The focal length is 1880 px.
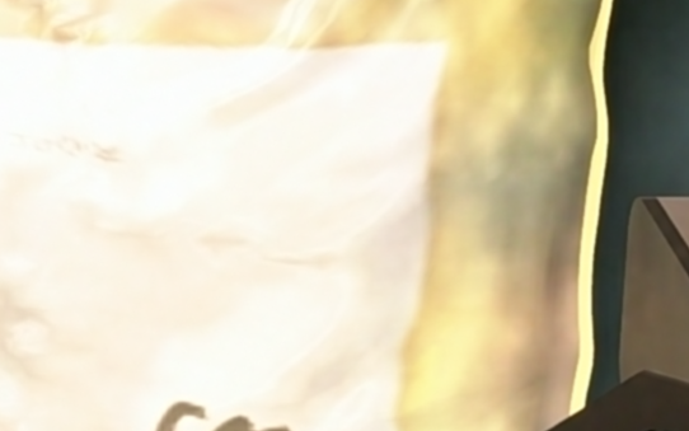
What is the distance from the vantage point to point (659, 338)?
172mm

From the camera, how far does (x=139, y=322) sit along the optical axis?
189mm

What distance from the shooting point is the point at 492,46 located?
185 mm

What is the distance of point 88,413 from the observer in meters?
0.192

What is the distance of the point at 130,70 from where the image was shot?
0.182 meters

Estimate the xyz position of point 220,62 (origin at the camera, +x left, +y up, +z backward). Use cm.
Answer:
(1.2, 1.5, -18.2)

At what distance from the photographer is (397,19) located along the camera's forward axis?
7.17 inches

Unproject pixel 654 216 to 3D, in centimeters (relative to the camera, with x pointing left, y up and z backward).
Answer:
(-2.9, 0.0, -17.5)

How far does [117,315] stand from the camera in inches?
7.47

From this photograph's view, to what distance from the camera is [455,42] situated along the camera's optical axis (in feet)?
0.602

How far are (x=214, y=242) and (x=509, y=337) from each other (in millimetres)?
33

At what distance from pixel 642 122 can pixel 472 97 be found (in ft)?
0.128

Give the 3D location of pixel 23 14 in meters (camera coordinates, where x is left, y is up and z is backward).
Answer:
(0.032, 0.020, -0.186)

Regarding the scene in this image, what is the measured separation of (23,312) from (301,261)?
3.0 cm

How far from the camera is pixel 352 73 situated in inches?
7.18
